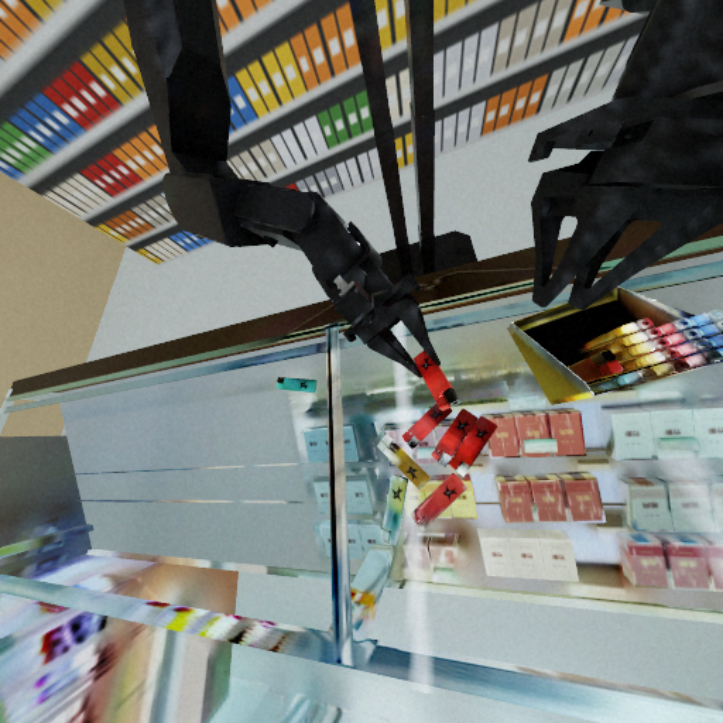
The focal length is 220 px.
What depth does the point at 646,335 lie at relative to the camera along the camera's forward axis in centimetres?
20.9

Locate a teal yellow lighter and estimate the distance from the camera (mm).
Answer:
(389, 526), 289 mm

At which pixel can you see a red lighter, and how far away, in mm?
(482, 427), 290 mm

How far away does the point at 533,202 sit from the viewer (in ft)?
0.528

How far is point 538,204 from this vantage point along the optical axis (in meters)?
0.156

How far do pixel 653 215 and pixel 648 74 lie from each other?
0.069m

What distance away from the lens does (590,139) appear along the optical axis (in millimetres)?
104

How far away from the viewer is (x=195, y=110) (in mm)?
314

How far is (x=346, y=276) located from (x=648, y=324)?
303mm

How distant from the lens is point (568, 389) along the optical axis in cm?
23.9

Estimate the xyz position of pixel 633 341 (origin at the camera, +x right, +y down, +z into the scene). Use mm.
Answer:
(264, -20, 212)

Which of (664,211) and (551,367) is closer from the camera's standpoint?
(664,211)

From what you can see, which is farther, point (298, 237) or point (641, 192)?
point (298, 237)

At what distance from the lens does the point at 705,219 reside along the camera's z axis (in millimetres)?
115

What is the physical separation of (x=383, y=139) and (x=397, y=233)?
27.8 cm

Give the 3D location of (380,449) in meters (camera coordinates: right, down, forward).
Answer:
(0.028, 0.130, 0.321)

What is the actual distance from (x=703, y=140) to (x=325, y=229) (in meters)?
0.256

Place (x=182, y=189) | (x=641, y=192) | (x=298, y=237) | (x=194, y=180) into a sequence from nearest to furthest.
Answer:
(x=641, y=192), (x=298, y=237), (x=194, y=180), (x=182, y=189)

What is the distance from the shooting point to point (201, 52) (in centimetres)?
27.5
